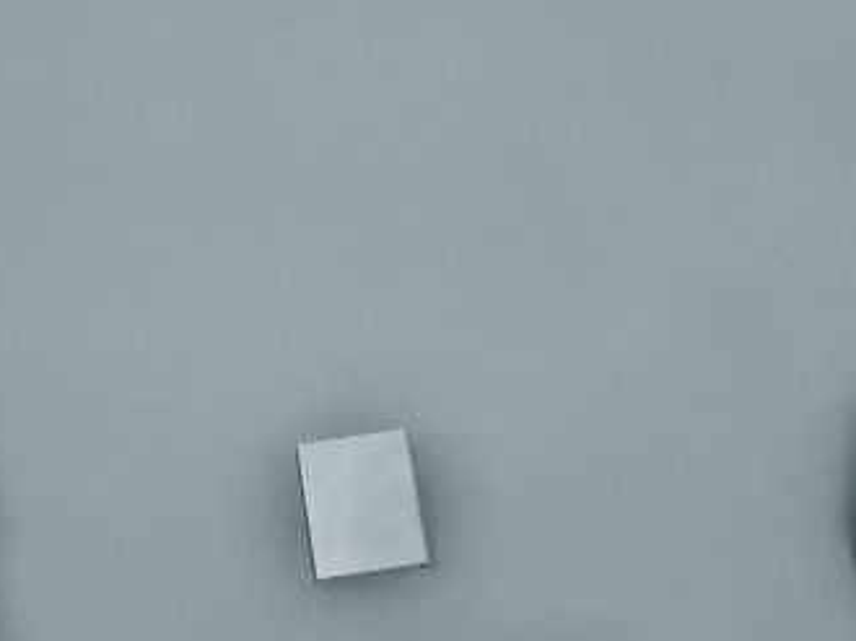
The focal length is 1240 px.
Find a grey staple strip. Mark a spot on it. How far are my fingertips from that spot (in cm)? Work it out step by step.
Where the fingertips would meet: pixel (382, 440), depth ≈ 11.7 cm
Grey staple strip: pixel (348, 538), depth ≈ 12.7 cm
Ahead = object depth − fingertip depth = 12.7 − 11.7 = 1.0 cm
Right of the fingertips ≈ -0.3 cm
Down from the fingertips ≈ 1.1 cm
Distance = √(ahead² + right² + down²) = √(1.0² + (-0.3)² + 1.1²) = 1.5 cm
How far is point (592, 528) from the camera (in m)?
0.13
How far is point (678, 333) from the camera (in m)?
0.14
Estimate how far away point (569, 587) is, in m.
0.13
